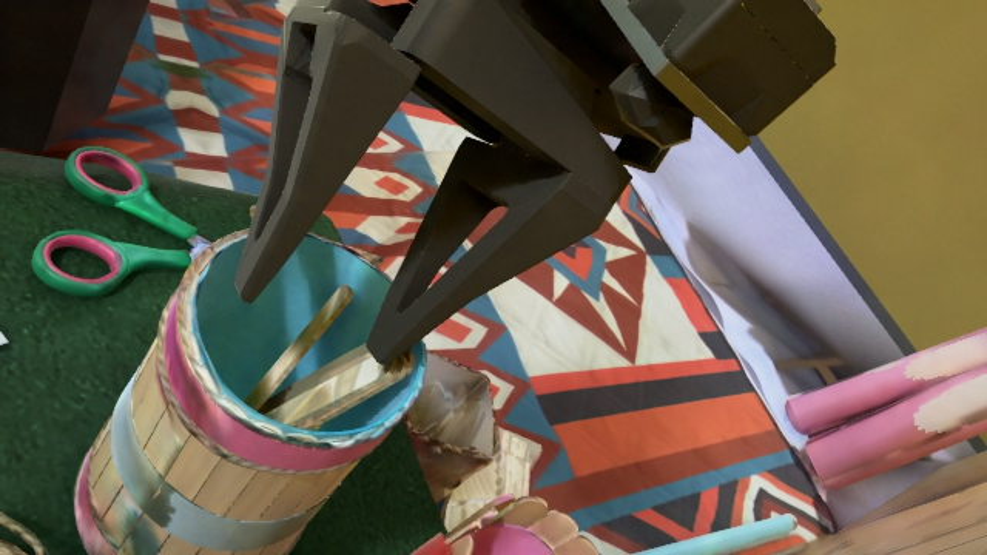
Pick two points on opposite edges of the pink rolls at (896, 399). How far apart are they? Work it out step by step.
True size ~ 14.1 cm
Edges: (884, 365), (917, 459)
Size in the image = sqrt((917 - 884)**2 + (459 - 365)**2) = 100 px
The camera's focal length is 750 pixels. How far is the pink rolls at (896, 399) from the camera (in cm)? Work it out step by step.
Depth = focal length * true size / size in the image = 750 * 14.1 / 100 = 105.8 cm
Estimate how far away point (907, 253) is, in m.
1.885
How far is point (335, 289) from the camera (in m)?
0.260
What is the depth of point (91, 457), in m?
0.260
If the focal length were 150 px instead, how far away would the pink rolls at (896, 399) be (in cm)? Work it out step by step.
Depth = focal length * true size / size in the image = 150 * 14.1 / 100 = 21.1 cm
